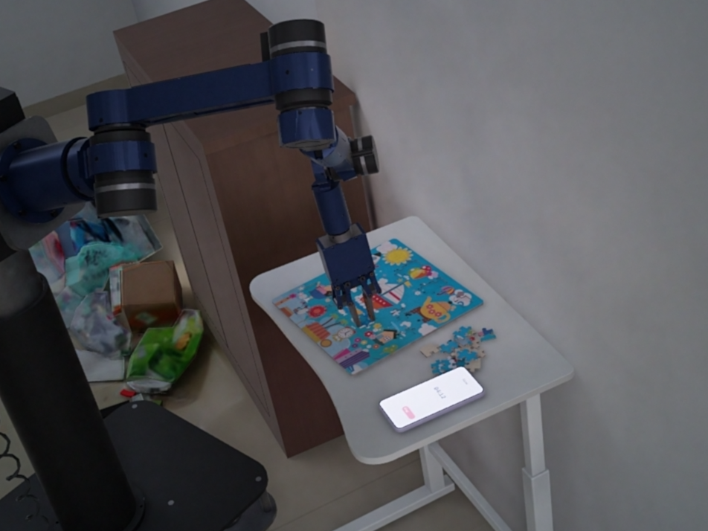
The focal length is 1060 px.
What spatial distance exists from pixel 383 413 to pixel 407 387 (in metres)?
0.077

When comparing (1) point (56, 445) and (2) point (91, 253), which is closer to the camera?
(1) point (56, 445)

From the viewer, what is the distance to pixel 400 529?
8.441 ft

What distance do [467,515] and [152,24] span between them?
5.052 ft

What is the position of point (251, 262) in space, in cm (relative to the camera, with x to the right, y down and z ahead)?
(-23.9, -0.8, 247.1)

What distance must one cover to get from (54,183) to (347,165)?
0.444m

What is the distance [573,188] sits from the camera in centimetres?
159.0

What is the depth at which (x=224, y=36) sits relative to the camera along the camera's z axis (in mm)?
2741

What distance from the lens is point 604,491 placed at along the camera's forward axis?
1.893 metres

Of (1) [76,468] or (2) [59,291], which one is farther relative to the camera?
(2) [59,291]

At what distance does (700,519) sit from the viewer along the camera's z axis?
159.9cm

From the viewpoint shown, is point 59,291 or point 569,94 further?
point 59,291

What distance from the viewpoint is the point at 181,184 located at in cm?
276.0

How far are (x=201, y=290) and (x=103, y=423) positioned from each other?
111.1cm

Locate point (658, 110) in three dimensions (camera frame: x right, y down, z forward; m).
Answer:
(0.378, -0.192, 1.313)

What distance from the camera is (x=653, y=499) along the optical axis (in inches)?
67.85

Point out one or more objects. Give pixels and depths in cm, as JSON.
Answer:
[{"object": "green plastic bag", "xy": [146, 362], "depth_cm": 312.4}, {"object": "mint bag", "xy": [96, 274], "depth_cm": 344.8}, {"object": "phone", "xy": [454, 381], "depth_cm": 182.0}, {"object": "crumpled greyish packaging", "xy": [106, 332], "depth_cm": 331.3}]

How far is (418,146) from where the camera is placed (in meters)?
2.119
